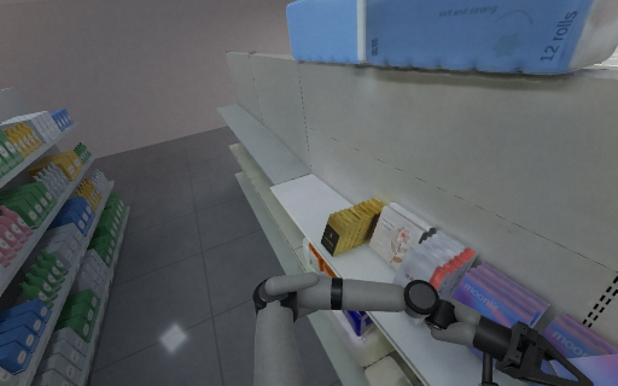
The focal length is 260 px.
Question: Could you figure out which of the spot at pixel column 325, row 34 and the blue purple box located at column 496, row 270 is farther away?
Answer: The spot at pixel column 325, row 34, it's more distant.

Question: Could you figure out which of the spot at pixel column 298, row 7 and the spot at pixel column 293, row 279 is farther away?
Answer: The spot at pixel column 298, row 7, it's more distant.

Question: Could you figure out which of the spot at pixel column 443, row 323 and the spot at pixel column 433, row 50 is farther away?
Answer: The spot at pixel column 433, row 50, it's more distant.

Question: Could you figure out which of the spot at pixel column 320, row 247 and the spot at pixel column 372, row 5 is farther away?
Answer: The spot at pixel column 320, row 247, it's more distant.

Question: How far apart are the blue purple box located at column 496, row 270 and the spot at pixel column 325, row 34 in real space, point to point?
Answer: 35.1 in or so.

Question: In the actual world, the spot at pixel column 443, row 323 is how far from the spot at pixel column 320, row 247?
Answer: About 21.3 in, straight-line.

